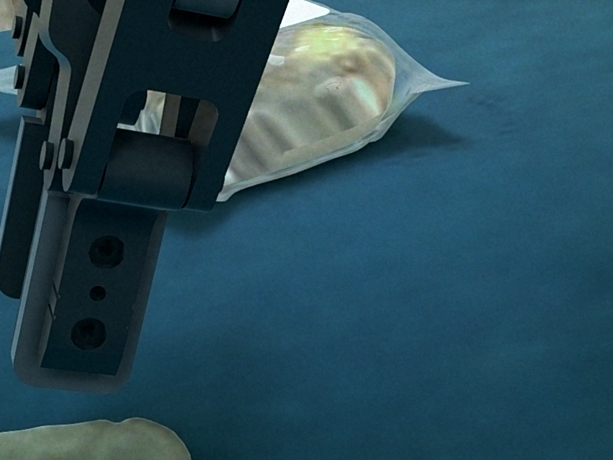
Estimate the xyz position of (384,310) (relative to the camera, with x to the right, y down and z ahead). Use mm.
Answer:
(18, 19, 371)

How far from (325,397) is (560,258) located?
8.0 cm

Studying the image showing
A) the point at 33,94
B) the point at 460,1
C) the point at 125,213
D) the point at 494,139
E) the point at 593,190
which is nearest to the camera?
the point at 125,213

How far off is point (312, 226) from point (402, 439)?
0.12m

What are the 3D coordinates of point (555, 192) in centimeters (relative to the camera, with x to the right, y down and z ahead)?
(6.7, -1.0, 42.0)

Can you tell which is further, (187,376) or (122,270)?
(187,376)

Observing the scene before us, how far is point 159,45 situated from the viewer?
0.23 m

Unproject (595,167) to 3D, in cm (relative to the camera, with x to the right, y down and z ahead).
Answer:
(8.0, -1.7, 43.1)

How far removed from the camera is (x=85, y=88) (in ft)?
0.82

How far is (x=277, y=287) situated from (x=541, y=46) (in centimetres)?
18.6

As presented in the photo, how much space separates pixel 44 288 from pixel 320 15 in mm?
218

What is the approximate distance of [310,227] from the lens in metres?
0.42

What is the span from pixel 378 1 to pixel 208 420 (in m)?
0.32

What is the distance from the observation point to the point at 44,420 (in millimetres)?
345

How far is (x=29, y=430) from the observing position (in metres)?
0.32

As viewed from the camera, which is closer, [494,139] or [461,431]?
[461,431]

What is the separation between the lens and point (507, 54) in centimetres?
53.3

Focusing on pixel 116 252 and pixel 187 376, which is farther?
pixel 187 376

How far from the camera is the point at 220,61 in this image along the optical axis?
0.782 feet

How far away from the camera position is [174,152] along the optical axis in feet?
0.83

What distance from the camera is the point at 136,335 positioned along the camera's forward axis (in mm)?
289

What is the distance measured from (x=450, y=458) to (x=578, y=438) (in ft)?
0.08

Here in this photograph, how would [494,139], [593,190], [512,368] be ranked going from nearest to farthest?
[512,368]
[593,190]
[494,139]
